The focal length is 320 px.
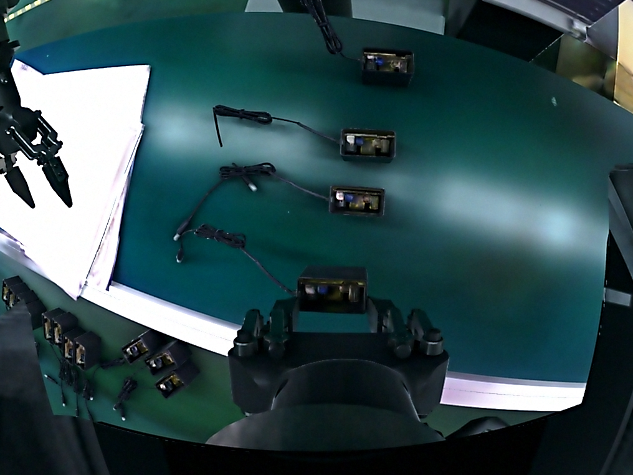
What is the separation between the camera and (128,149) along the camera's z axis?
34.3 centimetres

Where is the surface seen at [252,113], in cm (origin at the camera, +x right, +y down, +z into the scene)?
(-6.2, -12.0, 28.9)

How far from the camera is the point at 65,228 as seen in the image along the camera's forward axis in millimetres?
373

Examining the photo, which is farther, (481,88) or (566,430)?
(481,88)

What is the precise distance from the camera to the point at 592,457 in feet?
0.04

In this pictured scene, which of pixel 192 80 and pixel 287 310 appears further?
pixel 192 80

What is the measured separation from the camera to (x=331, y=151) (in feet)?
1.04

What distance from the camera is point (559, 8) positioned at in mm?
436

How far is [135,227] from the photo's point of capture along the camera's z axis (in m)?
0.36

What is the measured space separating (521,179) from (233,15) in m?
0.38

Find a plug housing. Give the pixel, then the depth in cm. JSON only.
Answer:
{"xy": [334, 281], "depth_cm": 22.7}

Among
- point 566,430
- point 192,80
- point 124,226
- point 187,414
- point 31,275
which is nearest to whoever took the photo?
point 566,430

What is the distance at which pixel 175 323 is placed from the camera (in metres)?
0.35

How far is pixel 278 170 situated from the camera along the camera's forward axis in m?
0.33

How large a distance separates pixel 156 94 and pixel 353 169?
0.862 ft

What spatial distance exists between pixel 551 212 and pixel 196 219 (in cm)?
40.4

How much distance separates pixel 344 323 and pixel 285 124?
22.2 cm

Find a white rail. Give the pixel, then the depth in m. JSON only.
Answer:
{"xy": [123, 302], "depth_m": 0.361}

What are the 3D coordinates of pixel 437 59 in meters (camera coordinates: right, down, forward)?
(0.129, -0.190, 0.289)
